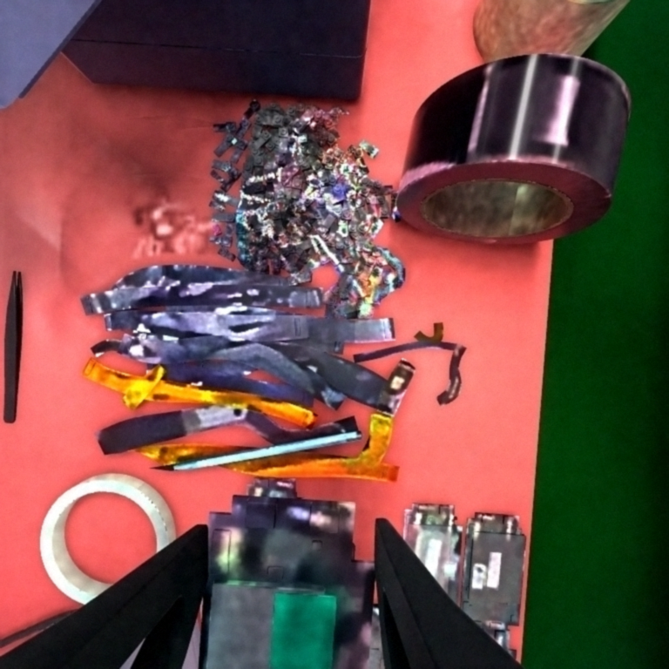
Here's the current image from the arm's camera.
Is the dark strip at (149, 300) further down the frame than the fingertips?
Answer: No.
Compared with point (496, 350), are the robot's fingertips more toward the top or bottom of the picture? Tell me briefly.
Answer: The robot's fingertips are closer to the bottom edge than point (496, 350).
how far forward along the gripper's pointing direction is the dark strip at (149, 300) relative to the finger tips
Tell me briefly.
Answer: About 6.8 inches, forward only.
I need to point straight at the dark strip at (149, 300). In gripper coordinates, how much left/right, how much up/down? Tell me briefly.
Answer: Move the gripper 5.3 inches left and 1.9 inches up.
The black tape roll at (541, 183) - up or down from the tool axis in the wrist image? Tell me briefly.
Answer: Camera frame says up.
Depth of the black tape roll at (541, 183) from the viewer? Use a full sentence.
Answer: The camera is 5.8 inches from the black tape roll at (541, 183).
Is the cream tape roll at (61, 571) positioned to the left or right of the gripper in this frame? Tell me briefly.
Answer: Left.
